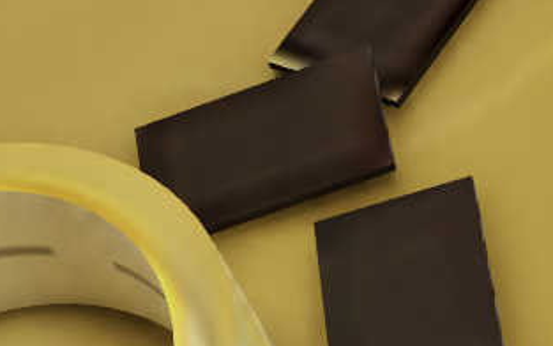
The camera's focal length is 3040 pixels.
Question: At what distance from the camera does point (221, 225) appear (cm)?
Answer: 42.3 centimetres

Question: Please report the distance between the lens and point (15, 168). Give it in cm.
Answer: 40.6 centimetres

Question: How far back from the lens is point (174, 232) (cm)?
Answer: 38.8 centimetres

Question: Depth reading at point (288, 120) (cm)?
Answer: 42.9 centimetres

Question: How far apart, point to point, are point (288, 120) and point (174, 232) (cm)?
Answer: 4.6 centimetres

Question: Please report the distance between the lens and point (181, 182). Give it in cm.
Answer: 42.9 centimetres

Question: What distance is point (267, 101) from the camera at (cm)?
Answer: 43.2 centimetres

